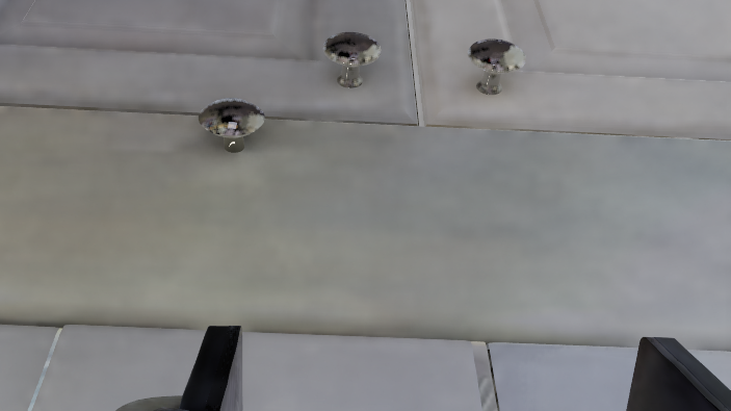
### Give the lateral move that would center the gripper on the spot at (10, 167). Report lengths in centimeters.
Something like 16.9 cm to the left.

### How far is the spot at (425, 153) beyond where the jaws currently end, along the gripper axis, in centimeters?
The spot at (425, 153): 21.1 cm.

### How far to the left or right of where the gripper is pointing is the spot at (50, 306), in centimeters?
Something like 13.2 cm to the left.

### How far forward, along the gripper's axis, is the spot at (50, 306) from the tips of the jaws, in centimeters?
Something like 12.2 cm.

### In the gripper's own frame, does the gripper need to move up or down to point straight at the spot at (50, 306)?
Move down.

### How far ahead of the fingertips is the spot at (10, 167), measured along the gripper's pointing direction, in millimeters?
I'd say 195 mm.

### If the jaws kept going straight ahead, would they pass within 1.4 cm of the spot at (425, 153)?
no

